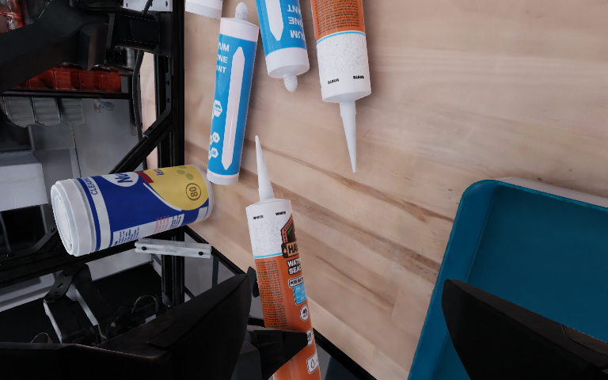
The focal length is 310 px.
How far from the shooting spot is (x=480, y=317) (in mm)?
80

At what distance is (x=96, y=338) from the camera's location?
2.088 feet

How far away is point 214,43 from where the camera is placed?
1.540ft

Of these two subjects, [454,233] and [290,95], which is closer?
[454,233]

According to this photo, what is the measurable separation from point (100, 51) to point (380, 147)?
1.392 feet

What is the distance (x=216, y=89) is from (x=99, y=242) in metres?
0.270

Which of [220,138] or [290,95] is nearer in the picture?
[290,95]

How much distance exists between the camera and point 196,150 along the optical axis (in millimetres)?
564

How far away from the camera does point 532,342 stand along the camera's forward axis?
0.064 meters

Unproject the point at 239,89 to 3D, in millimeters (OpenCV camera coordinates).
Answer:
(-85, -131, 403)

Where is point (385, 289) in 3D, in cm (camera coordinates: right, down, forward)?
(9.2, 11.1, 34.5)

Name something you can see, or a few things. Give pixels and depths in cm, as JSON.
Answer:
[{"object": "orange sealant tube", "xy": [284, 285], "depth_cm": 30.0}, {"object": "wipes tub", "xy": [163, 208], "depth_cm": 48.4}]

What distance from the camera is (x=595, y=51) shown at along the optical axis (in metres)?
0.202

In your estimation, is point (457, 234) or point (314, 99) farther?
point (314, 99)

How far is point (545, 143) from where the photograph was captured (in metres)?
0.228

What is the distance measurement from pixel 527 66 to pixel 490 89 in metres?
0.027

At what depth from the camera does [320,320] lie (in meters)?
0.427

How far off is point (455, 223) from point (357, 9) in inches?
8.07
